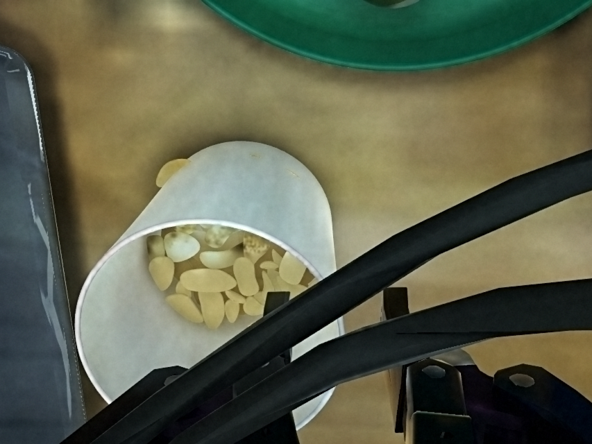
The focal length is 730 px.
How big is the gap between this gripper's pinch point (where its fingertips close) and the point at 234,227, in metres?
0.052

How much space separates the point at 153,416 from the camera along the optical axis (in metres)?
0.075

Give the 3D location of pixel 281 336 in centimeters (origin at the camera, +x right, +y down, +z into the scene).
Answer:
(-0.2, 1.2, 7.6)

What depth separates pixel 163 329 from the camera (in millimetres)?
241

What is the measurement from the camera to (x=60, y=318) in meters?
0.266

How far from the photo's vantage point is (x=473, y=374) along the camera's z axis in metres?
0.171

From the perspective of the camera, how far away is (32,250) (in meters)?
0.257

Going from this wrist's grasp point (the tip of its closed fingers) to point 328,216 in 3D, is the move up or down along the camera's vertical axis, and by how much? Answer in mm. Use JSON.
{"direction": "up", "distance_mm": 32}

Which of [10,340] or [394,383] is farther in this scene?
[10,340]

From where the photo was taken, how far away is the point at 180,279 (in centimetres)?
24.8

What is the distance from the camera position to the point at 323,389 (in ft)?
0.226

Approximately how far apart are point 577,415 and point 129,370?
0.127 m

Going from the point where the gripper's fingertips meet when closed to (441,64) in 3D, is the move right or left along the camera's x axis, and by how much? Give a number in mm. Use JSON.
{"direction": "right", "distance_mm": 32}

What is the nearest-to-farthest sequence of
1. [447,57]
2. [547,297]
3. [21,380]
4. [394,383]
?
[547,297], [394,383], [447,57], [21,380]

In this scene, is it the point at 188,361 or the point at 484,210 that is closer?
the point at 484,210

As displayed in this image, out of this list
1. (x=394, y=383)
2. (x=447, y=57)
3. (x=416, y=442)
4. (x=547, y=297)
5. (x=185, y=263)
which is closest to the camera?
(x=547, y=297)

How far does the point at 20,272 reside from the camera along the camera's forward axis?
0.260m

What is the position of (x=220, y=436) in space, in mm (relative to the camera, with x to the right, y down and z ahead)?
(-7, 20, 69)

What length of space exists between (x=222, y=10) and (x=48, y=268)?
0.366 feet

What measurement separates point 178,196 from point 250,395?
139 mm

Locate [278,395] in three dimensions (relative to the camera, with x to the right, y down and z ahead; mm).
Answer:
(-2, 16, 68)

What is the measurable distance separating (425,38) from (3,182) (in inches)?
5.87

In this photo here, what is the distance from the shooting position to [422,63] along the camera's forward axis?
0.223 m

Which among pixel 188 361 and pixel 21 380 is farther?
pixel 21 380

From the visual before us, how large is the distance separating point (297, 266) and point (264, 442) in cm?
11.1

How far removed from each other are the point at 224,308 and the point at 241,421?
0.186m

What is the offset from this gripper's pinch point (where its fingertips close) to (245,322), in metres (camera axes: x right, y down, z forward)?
(-0.031, 0.007, 0.051)
